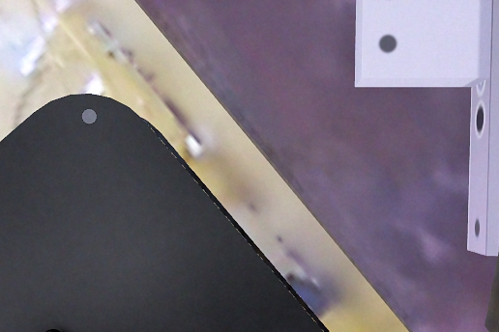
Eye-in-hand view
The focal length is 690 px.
[request] What's the planar correction from the current tool axis to the spot at (x=477, y=240)? Measure in meters. Round it.
[reply] right 0.07 and down 0.05
[request] How far in front of the end effector tip, along its axis, is the spot at (x=448, y=3)? Measure in meters. Round it. Digits only.
[reply] 0.12
[request] How far apart sideways are the gripper tips and the spot at (x=434, y=85), and in what direction? Measure in meters. Round it.
[reply] right 0.05
[request] Tell me whether the jaws would still fall short of the spot at (x=434, y=85) once pushed 0.09 m along their axis.
[reply] yes
[request] vertical offset, wrist-cam image, gripper line to the spot at (x=448, y=3)
Measure in meters. Round it.
[reply] up 0.01
[request] Determine the axial distance between the fingertips and the spot at (x=477, y=240). Measure in meters. Round it. Digits only.
[reply] 0.10
[request] lateral delta fingertips to the spot at (x=448, y=3)
Measure in meters. Round it.
[reply] right 0.05
